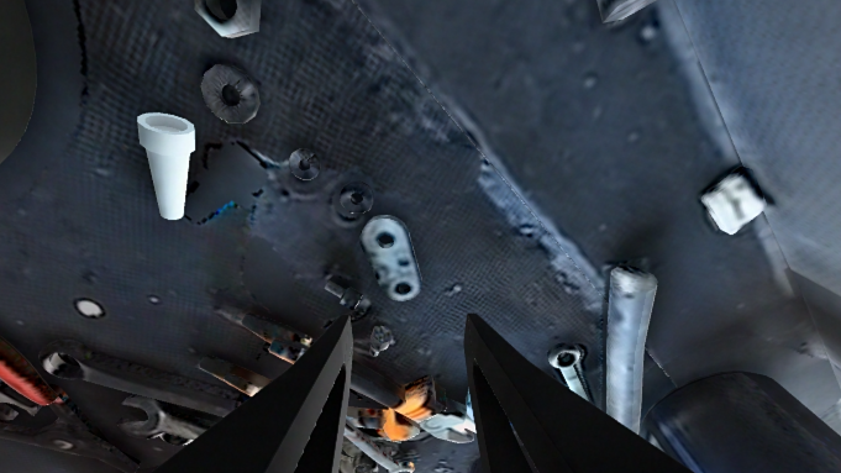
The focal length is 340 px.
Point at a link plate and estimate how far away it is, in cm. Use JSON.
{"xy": [393, 256], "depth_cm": 14.9}
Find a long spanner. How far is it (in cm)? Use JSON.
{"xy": [174, 387], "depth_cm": 18.1}
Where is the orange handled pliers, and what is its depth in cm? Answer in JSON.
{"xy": [401, 408], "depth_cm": 18.7}
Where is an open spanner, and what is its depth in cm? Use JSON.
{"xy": [159, 411], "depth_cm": 19.0}
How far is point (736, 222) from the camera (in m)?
0.142
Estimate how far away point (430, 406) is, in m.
0.187
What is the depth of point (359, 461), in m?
0.215
